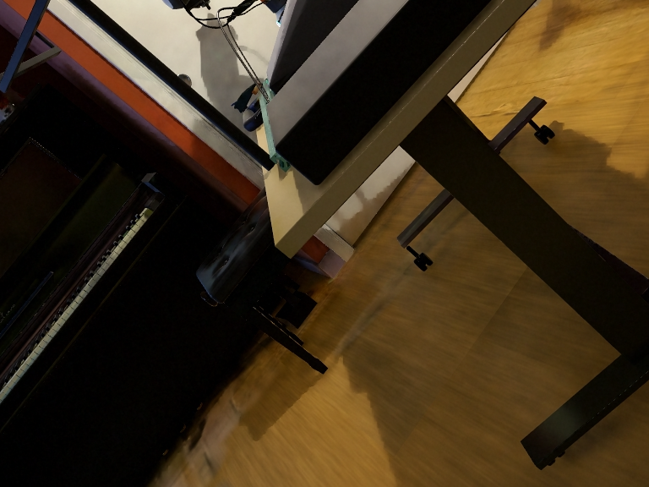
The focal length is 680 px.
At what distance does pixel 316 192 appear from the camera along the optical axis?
1.008 metres

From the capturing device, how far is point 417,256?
219.5 cm

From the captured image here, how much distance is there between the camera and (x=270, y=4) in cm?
179.5

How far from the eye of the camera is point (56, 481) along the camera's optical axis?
268.7cm

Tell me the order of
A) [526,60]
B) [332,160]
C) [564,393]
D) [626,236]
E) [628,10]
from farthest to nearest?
[526,60] → [628,10] → [626,236] → [564,393] → [332,160]

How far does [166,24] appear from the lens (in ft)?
7.892

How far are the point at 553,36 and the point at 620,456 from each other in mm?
1823

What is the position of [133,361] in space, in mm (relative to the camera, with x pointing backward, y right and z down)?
(-2751, -779, 482)

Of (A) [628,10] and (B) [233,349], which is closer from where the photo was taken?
(A) [628,10]

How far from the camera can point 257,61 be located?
253.8 cm

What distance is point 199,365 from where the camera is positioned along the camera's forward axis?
9.355 feet

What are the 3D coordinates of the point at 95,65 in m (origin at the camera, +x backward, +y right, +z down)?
(-2.321, -0.789, -0.614)

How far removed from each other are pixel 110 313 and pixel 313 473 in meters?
1.181

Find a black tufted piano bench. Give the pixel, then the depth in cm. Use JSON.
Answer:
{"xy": [231, 272], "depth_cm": 210.2}

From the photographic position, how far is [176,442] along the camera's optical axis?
9.381 feet

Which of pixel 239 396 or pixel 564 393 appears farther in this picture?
pixel 239 396

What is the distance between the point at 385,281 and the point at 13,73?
137.4 centimetres

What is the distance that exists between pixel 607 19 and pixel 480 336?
130.0 centimetres
